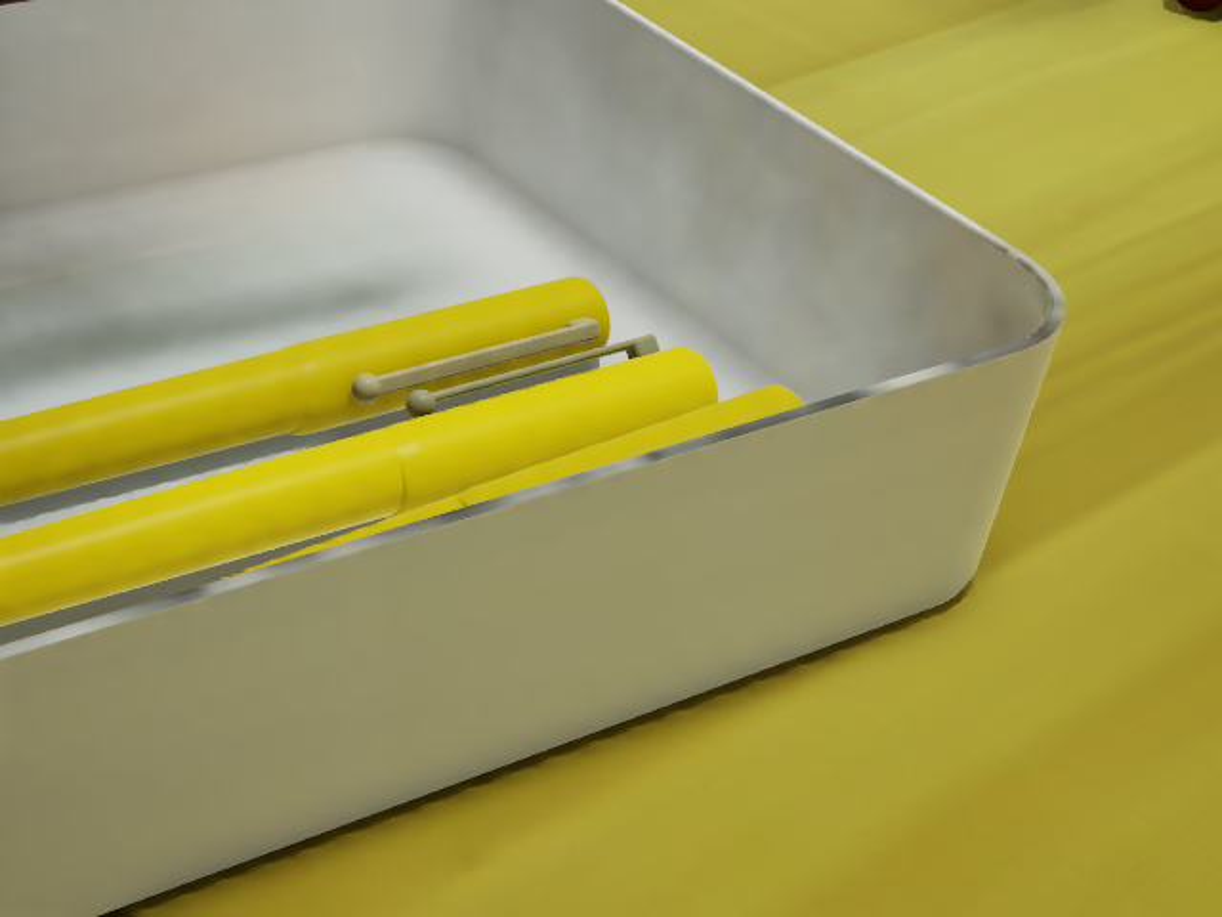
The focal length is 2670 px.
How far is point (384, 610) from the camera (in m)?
0.33
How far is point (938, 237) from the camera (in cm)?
42.3
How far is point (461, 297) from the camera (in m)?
0.48
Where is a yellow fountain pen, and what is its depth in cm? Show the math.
Position in the image: (134, 446)
Edges: (139, 386), (159, 465)
Size in pixels = √((159 − 139)² + (465 − 386)²) = 81 px
Actual size ≈ 1.3 cm
Depth = focal length × actual size ÷ size in pixels = 2670 × 1.3 ÷ 81 = 42.9 cm
